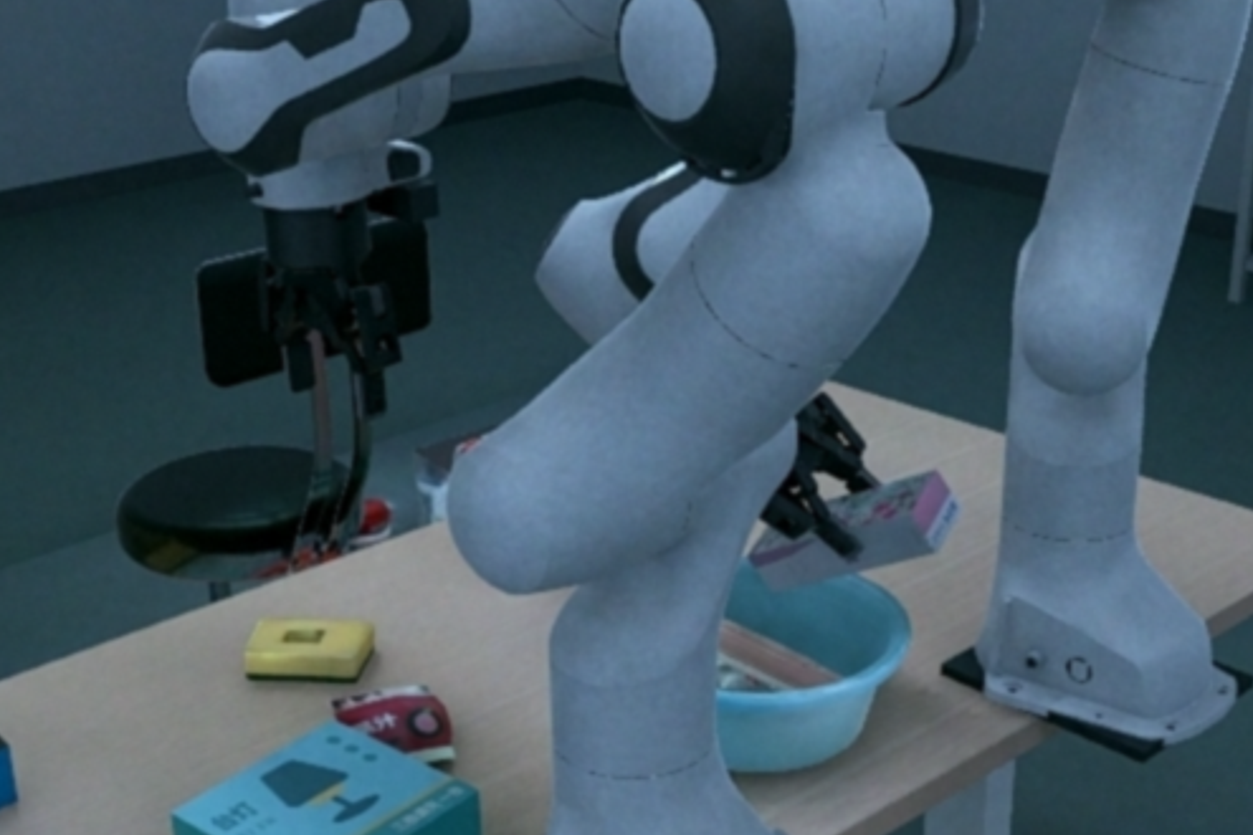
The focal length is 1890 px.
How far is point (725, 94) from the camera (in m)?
0.906
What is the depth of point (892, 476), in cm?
202.9
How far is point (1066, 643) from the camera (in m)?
1.550
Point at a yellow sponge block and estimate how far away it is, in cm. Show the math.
Location: (310, 654)
Endpoints: (246, 650), (374, 650)
Apparent size = 374 - 246 = 128 px
True size ≈ 10.9 cm
Distance = focal length * true size / apparent size = 1890 * 10.9 / 128 = 160.9 cm
